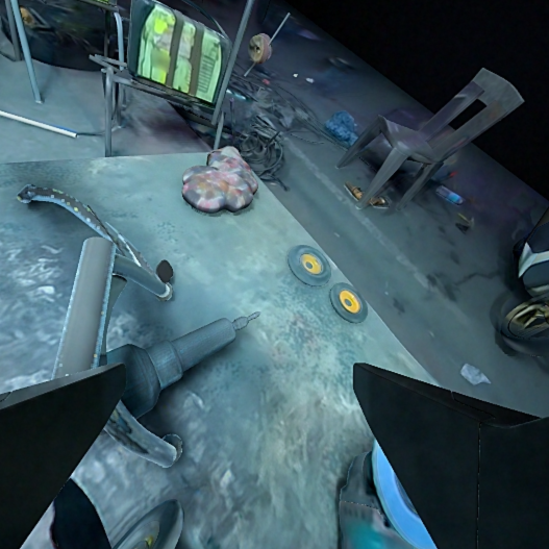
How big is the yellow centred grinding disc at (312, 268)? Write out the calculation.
True size ≈ 9.6 cm
Opposite edges: (291, 248), (327, 283)
Size in pixels = √((327 - 291)² + (283 - 248)²) = 50 px
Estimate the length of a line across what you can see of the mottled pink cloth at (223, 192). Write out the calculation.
True size ≈ 10.9 cm
Opposite edges: (204, 165), (237, 211)
Size in pixels = √((237 - 204)² + (211 - 165)²) = 57 px
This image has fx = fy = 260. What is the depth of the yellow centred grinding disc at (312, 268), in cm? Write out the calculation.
Depth = focal length · true size / size in pixels = 260 · 9.6 / 50 = 49.9 cm
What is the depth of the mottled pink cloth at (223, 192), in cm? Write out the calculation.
Depth = focal length · true size / size in pixels = 260 · 10.9 / 57 = 49.7 cm
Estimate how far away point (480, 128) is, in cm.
142.9
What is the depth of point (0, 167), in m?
0.379
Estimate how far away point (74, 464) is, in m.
0.073
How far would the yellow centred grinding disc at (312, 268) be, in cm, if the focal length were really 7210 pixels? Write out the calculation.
Depth = focal length · true size / size in pixels = 7210 · 9.6 / 50 = 1384.3 cm
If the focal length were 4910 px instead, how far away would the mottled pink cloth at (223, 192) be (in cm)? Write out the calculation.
Depth = focal length · true size / size in pixels = 4910 · 10.9 / 57 = 938.9 cm
